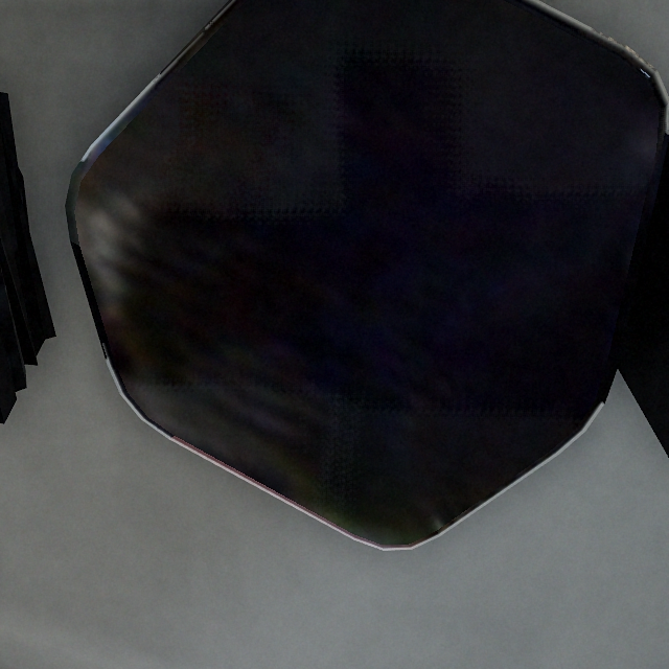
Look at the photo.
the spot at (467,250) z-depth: 64 millimeters
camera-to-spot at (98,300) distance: 68 millimeters
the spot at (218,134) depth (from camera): 63 millimeters
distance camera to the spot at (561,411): 67 millimeters
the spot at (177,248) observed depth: 66 millimeters
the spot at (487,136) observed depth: 62 millimeters
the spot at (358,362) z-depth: 68 millimeters
